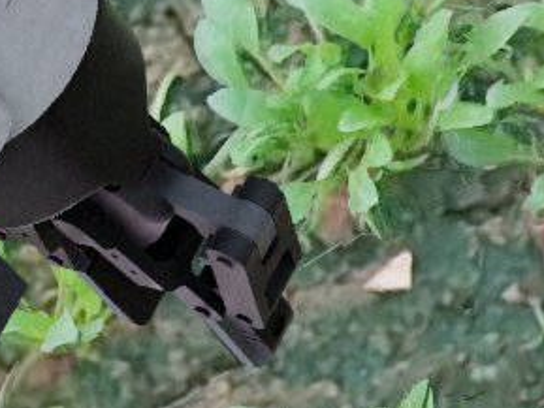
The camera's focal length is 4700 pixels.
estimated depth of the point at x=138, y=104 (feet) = 4.2
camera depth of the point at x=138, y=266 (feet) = 4.3
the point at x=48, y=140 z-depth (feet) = 4.1
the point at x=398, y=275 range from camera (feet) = 6.0
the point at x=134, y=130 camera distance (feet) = 4.2
